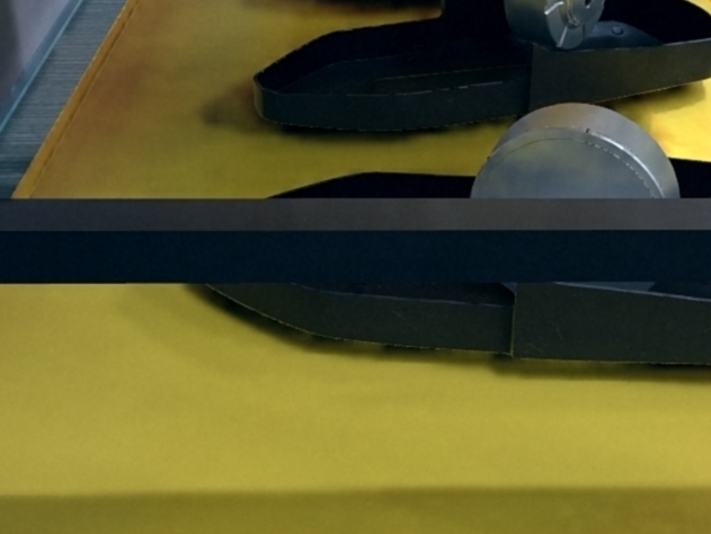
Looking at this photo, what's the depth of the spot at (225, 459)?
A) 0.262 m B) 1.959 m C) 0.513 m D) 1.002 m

C

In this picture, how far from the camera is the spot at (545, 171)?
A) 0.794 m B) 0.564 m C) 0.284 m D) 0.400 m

B

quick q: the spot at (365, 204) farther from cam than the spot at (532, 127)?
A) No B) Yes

A

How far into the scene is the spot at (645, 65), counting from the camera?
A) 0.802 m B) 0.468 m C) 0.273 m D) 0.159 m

A

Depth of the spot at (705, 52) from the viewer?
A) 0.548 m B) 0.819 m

B

